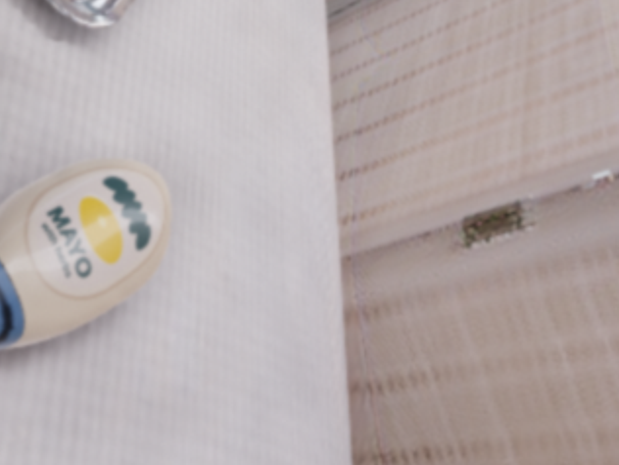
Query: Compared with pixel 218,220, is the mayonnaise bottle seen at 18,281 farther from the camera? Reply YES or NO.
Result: NO
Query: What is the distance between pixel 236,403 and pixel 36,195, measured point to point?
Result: approx. 19 cm
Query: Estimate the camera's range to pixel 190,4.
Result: approx. 52 cm
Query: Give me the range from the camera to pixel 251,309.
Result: approx. 48 cm
